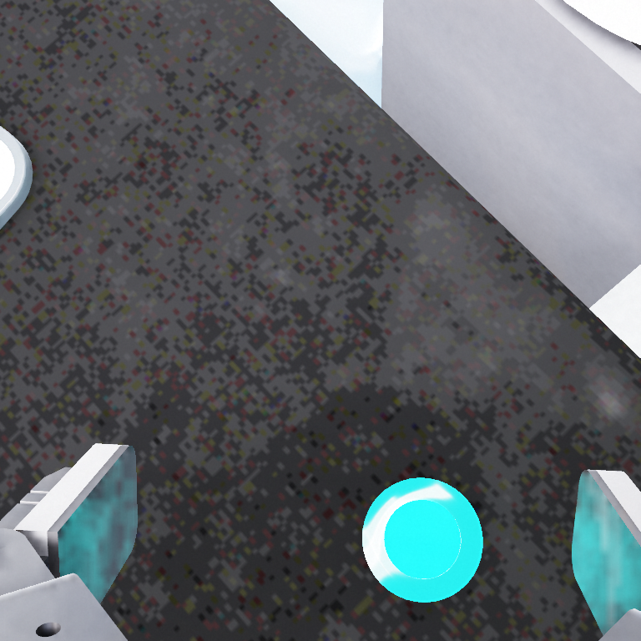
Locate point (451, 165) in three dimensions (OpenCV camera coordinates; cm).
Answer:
(6.1, -7.3, 35.2)

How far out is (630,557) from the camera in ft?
0.374

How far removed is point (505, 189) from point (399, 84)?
0.222 feet

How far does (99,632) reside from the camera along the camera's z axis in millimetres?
78

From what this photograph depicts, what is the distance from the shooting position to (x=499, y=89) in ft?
0.878

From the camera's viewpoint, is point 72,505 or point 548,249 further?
point 548,249

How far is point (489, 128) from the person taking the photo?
0.295m

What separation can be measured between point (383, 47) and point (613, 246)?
12.9cm

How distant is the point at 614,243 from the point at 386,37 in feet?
0.414

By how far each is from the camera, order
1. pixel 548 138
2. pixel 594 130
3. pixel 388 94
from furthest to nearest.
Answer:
pixel 388 94 > pixel 548 138 > pixel 594 130

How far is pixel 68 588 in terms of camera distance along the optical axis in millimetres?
85

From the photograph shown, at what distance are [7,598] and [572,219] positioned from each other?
257mm

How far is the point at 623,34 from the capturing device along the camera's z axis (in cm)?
20.1

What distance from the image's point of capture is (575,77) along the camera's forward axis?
0.226m

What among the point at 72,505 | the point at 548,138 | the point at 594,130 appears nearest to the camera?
the point at 72,505

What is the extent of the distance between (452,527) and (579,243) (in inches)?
6.47

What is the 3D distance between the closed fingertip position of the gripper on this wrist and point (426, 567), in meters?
0.039

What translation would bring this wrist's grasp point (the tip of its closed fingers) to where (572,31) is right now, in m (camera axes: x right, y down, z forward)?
(0.065, -0.117, 0.062)

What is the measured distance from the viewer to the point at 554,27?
21.8 cm

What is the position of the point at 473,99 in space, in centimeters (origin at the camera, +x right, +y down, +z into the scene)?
(5.9, -8.5, 28.9)

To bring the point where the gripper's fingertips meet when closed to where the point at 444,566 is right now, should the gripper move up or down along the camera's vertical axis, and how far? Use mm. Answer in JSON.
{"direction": "down", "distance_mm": 23}

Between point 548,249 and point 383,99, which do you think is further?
point 383,99

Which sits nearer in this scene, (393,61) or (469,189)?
(393,61)

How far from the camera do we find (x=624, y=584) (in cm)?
11.6

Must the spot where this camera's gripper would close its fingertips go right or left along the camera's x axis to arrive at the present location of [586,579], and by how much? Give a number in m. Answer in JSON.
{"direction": "right", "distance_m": 0.041}

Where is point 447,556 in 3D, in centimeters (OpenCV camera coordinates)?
(3.0, 5.5, 17.6)

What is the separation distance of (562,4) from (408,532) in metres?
0.154
